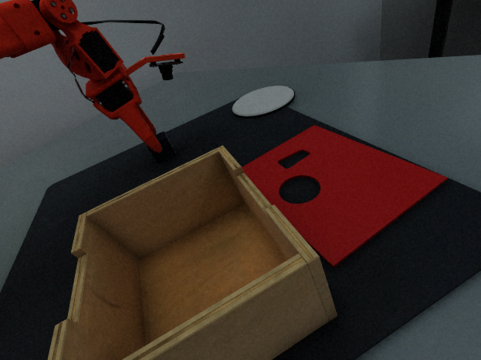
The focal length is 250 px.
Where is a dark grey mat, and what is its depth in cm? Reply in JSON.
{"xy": [421, 243], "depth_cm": 16.3}
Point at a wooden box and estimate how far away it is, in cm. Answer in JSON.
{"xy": [213, 287], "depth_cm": 17.6}
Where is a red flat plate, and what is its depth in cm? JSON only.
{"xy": [344, 213], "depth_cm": 19.5}
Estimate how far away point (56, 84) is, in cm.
61.2
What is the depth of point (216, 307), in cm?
9.9
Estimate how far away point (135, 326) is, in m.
0.16
